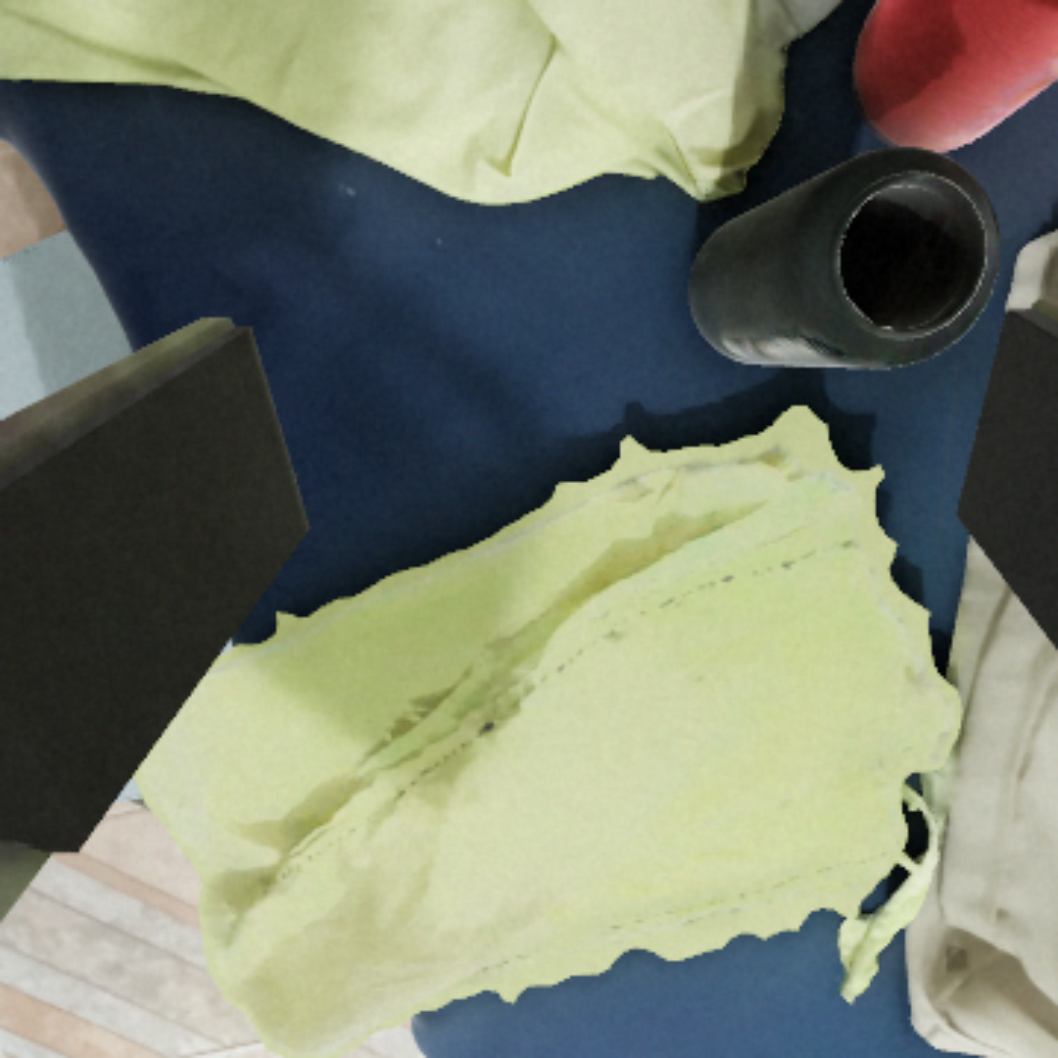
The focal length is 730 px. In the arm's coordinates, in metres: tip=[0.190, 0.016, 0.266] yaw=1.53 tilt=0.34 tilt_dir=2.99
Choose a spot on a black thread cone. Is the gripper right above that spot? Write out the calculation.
Black thread cone: at (756, 298)
Going straight down, the gripper lands at: (614, 389)
Gap right in the image ≈ 0.037 m
Gap up in the image ≈ 0.025 m
Image right, in the arm's axes = (cos(yaw), sin(yaw)) = (cos(1.53), sin(1.53)) = (0.041, 0.999)
Image up, in the arm's axes = (-sin(yaw), cos(yaw)) = (-0.999, 0.041)
Move = gap right * image right + gap up * image up = 0.037 * (0.041, 0.999) + 0.025 * (-0.999, 0.041) = (-0.023, 0.038) m
Goal = tip + move = (0.190, 0.016) + (-0.023, 0.038) = (0.167, 0.054) m
Length of the move = sqrt((-0.023)^2 + 0.038^2) = 0.044 m
Lined up (within 0.02 m)? 0.044 >= 0.02, so no
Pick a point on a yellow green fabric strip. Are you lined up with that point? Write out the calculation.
Yellow green fabric strip: at (868, 938)
Going straight down, the gripper lands at: (614, 389)
Gap right in the image ≈ 0.108 m
Gap up in the image ≈ -0.248 m
Image right, in the arm's axes = (cos(yaw), sin(yaw)) = (cos(1.53), sin(1.53)) = (0.041, 0.999)
Image up, in the arm's axes = (-sin(yaw), cos(yaw)) = (-0.999, 0.041)
Move = gap right * image right + gap up * image up = 0.108 * (0.041, 0.999) + (-0.248) * (-0.999, 0.041) = (0.252, 0.098) m
Goal = tip + move = (0.190, 0.016) + (0.252, 0.098) = (0.442, 0.114) m
Length of the move = sqrt(0.252^2 + 0.098^2) = 0.270 m
Lined up (within 0.02 m)? 0.270 >= 0.02, so no
